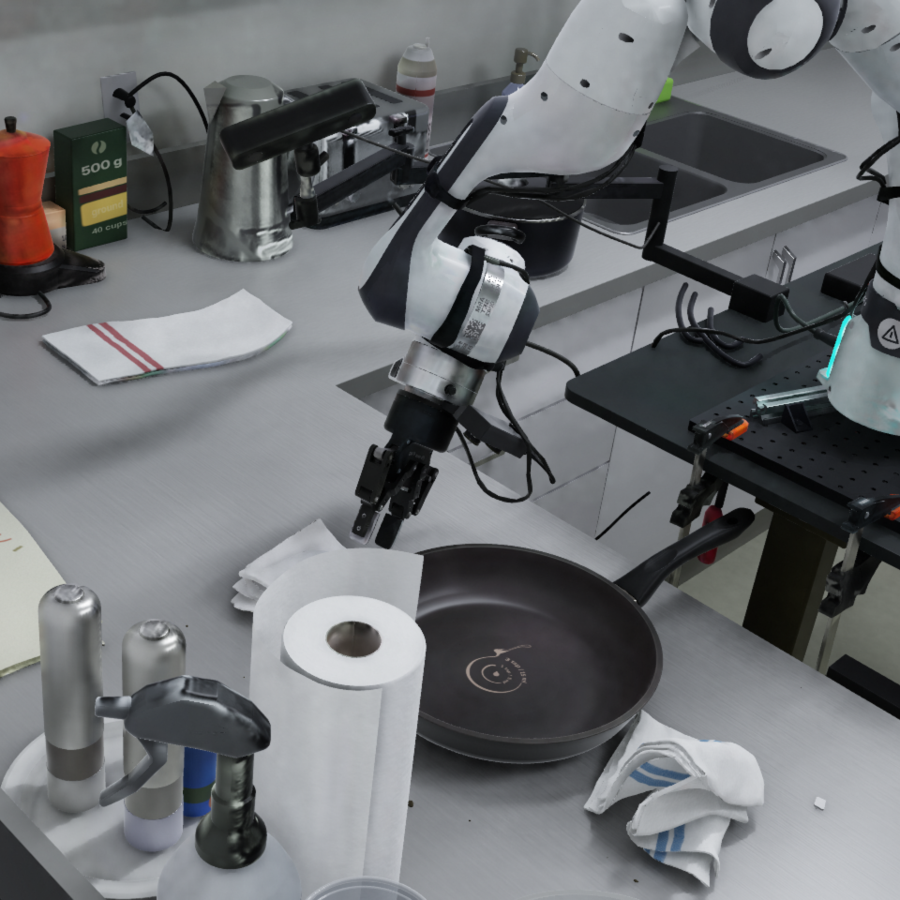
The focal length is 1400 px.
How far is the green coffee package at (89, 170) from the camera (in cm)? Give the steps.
Actual span ≈ 19.6 cm
Opposite edges: (89, 122), (91, 247)
Span in the image = √((91 - 89)² + (247 - 122)²) = 125 px
Distance = focal length × actual span / span in the image = 1400 × 19.6 / 125 = 219.5 cm
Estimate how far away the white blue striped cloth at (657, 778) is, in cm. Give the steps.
Actual span ≈ 12.3 cm
Opposite edges: (614, 753), (730, 822)
Span in the image = √((730 - 614)² + (822 - 753)²) = 135 px
Distance = focal length × actual span / span in the image = 1400 × 12.3 / 135 = 127.6 cm
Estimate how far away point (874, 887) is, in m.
1.230
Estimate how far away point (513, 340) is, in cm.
140.9
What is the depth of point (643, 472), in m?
2.771
